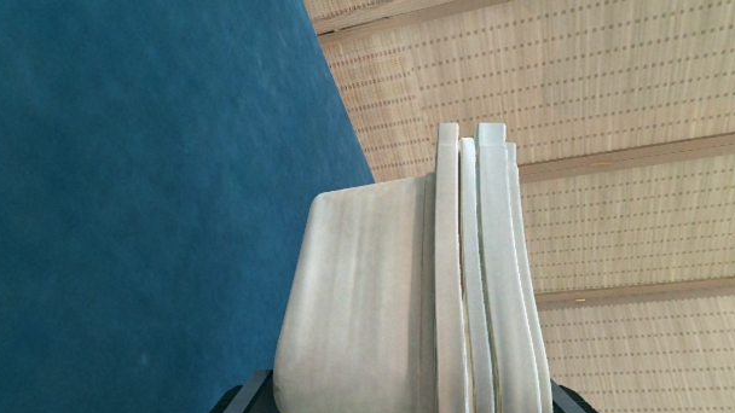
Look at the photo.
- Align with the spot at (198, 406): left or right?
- Left
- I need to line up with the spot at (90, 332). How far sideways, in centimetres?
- Left by 14.3 centimetres
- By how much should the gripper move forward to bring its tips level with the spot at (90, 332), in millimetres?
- About 61 millimetres
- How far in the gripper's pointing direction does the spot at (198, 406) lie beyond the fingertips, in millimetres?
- About 121 millimetres
